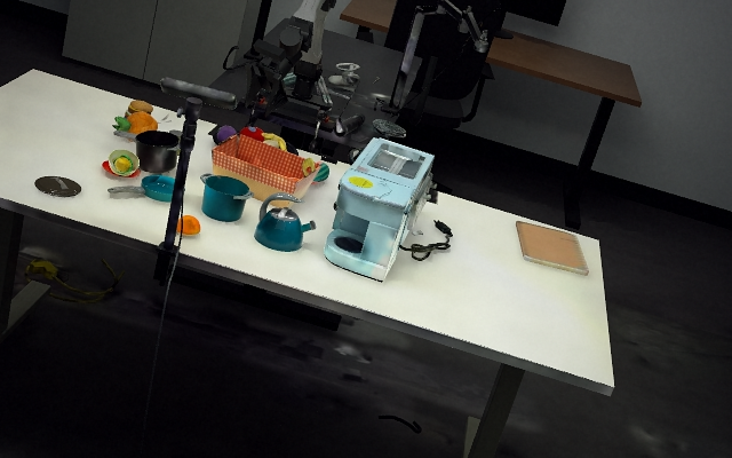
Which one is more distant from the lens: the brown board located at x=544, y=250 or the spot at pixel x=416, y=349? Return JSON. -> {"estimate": "spot at pixel x=416, y=349"}
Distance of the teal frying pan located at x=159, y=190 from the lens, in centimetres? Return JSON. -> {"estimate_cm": 295}
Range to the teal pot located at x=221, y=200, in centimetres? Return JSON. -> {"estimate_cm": 285}
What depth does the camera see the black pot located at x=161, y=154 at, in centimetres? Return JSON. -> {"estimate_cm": 301}
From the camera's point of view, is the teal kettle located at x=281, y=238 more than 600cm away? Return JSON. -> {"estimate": false}
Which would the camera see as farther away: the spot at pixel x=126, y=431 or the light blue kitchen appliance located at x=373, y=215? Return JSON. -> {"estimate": "spot at pixel x=126, y=431"}
